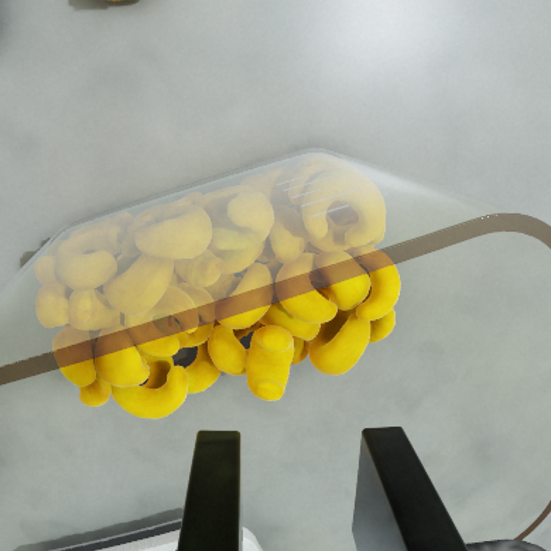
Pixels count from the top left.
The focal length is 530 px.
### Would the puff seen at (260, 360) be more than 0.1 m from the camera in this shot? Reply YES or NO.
YES.

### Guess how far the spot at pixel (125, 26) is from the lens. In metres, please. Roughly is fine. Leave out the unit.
0.20

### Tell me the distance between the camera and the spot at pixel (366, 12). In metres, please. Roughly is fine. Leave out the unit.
0.22

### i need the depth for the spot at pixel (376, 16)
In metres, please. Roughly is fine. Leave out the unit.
0.22

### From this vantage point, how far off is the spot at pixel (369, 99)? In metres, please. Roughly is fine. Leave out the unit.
0.23

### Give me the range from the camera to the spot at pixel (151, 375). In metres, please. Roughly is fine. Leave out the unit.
0.24

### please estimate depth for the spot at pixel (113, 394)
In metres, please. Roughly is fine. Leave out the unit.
0.22

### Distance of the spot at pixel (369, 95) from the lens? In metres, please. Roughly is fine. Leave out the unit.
0.23

